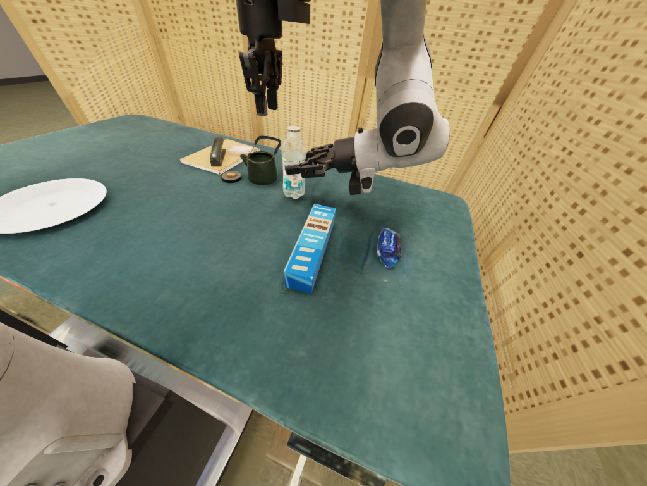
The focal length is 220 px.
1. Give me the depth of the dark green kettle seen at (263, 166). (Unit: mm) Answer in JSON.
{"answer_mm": 609}
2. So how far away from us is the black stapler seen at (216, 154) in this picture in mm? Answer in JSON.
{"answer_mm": 668}
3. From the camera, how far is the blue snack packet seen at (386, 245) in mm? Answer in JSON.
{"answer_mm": 472}
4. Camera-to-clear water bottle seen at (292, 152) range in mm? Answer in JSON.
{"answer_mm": 504}
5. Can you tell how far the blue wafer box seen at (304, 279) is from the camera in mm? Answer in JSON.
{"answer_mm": 372}
